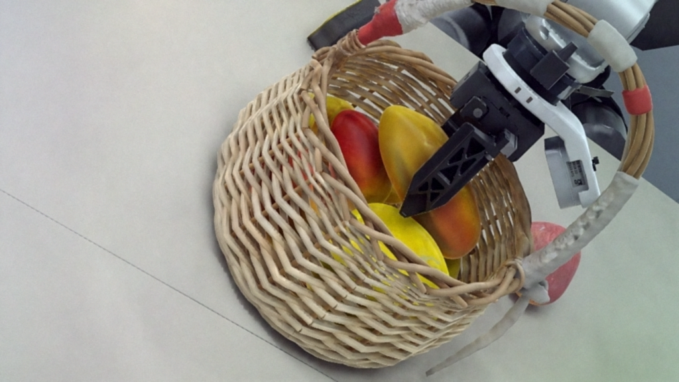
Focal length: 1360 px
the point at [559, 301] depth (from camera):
109.2cm
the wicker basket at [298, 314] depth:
84.7cm
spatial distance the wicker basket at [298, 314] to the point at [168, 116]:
16.5cm
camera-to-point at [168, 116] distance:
90.5cm
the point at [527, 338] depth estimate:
104.0cm
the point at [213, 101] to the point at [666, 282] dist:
49.0cm
